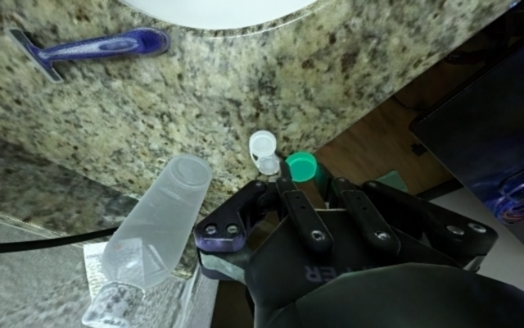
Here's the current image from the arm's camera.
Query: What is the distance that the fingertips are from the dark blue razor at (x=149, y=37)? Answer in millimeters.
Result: The Euclidean distance from the gripper fingertips to the dark blue razor is 171 mm.
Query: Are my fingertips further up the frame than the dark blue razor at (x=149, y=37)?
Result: No.
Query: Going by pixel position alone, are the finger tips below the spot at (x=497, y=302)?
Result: No.
